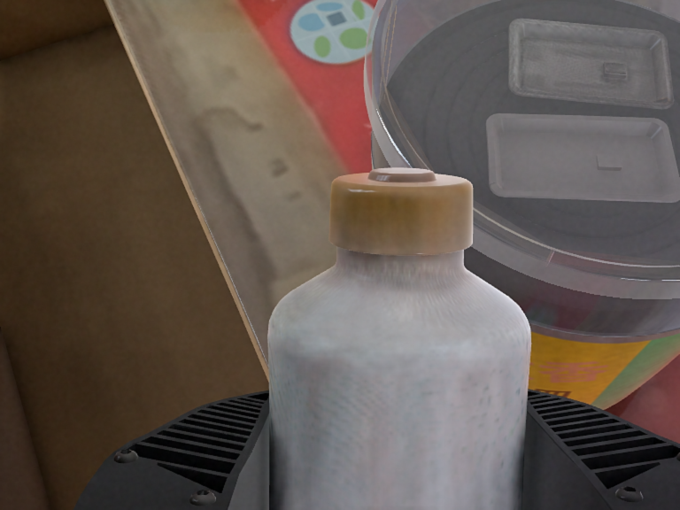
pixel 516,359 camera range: 142 mm.
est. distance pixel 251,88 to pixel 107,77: 248 mm.
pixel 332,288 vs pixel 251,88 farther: Pixel 251,88.
